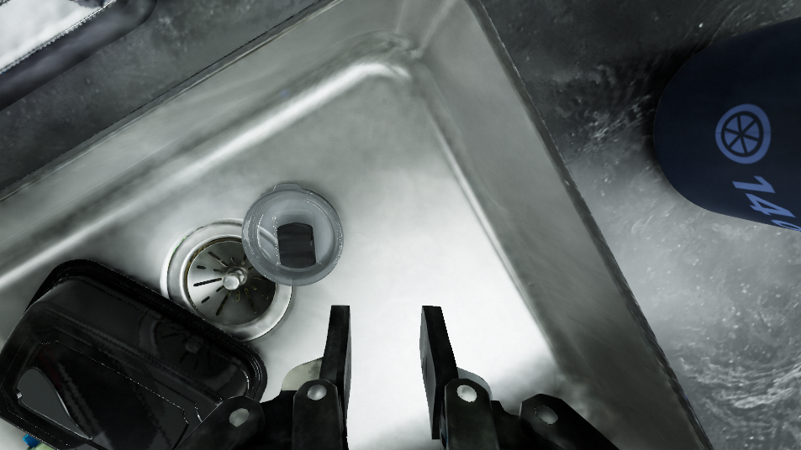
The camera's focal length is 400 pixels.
gap between jaw tips and the clear lid at pixel [303, 238]?
21.0 cm

Which way, up or down in its own camera frame, should the end effector shift to point directly at the black container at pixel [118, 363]?
Down

Left of the end effector or right of it, where's the sink strainer?
Left

What is the depth gap between the gripper fingertips and the sink strainer, along the approach direction only?
21.2 cm

Is moving up or moving down in the wrist cam view what aims the gripper at pixel [589, 165]?
Up

